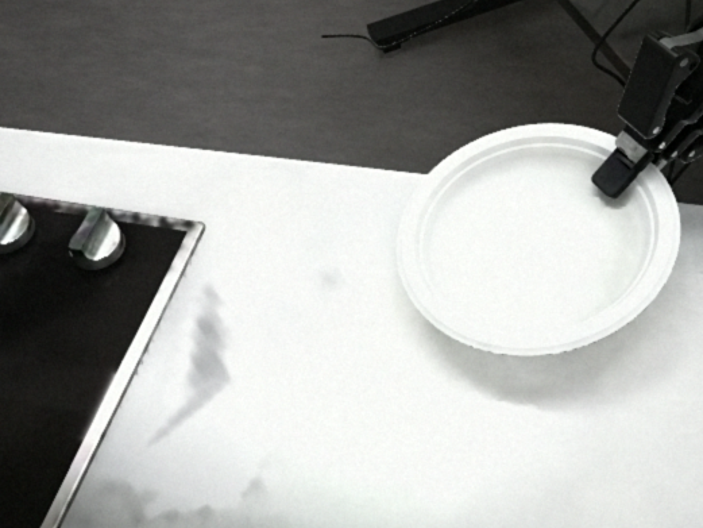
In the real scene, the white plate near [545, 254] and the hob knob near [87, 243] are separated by 31.7 cm, point to point.
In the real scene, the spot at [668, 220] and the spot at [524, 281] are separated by 9.4 cm, point to point.
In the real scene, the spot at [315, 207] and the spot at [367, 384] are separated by 15.5 cm, point to point.
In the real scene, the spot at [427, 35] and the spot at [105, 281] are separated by 160.0 cm, point to point.
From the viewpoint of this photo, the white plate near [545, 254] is 54.5 cm away.
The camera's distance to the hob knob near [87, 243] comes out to 61.0 cm.
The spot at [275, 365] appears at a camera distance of 56.1 cm.
